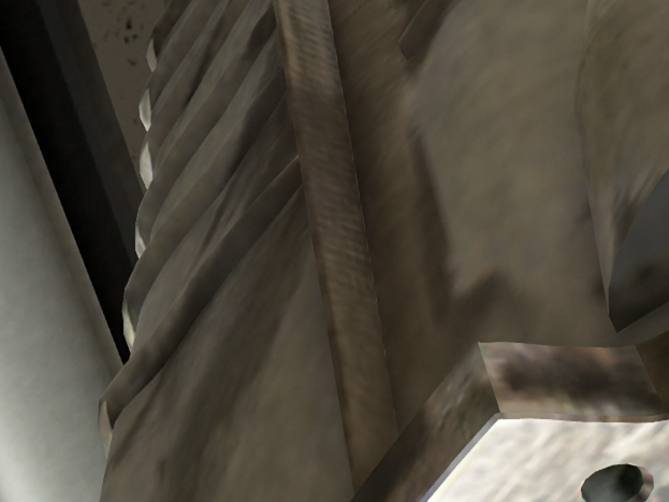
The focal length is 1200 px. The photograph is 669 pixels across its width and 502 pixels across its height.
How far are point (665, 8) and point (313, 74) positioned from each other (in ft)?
0.34

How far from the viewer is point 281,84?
10.67 inches

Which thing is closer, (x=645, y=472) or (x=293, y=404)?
(x=645, y=472)

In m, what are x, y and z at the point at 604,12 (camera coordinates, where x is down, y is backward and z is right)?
(-0.032, -0.159, 0.036)

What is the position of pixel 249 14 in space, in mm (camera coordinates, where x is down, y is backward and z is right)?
(-64, -331, -23)

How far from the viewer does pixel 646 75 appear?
13.9 centimetres

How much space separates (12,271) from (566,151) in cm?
25.4

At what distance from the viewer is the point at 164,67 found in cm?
38.9

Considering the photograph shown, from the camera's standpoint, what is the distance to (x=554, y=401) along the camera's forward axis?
0.383ft

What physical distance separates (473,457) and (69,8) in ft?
1.19

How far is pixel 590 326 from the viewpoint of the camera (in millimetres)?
143

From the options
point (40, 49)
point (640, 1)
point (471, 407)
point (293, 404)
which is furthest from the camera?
point (40, 49)

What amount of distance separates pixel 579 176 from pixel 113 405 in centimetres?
14.2

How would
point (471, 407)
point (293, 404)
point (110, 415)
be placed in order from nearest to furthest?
point (471, 407)
point (293, 404)
point (110, 415)

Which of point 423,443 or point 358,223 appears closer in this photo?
point 423,443

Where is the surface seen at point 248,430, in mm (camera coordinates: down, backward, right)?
(31, -206, -15)

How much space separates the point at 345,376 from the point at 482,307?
22 millimetres

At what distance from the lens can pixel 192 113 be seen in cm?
34.4

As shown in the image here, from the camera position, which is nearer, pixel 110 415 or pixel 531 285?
pixel 531 285

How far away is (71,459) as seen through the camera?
16.36 inches

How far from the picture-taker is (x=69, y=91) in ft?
1.44

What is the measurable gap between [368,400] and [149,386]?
10.6 cm

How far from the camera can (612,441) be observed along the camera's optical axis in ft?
0.39
